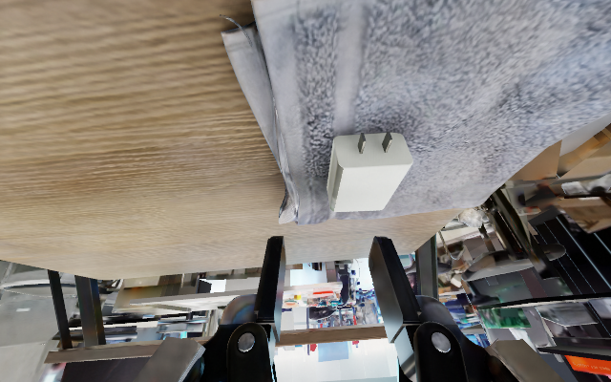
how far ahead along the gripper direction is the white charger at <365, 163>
21 mm.
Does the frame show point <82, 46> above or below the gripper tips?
Above.
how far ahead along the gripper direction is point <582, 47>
29 mm.
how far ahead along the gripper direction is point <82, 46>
40 mm.
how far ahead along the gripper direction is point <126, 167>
65 mm.
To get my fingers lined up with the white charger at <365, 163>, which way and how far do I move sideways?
18 mm to the right.
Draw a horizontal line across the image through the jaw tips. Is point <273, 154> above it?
Yes.
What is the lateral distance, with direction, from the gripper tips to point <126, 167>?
142 mm to the left.
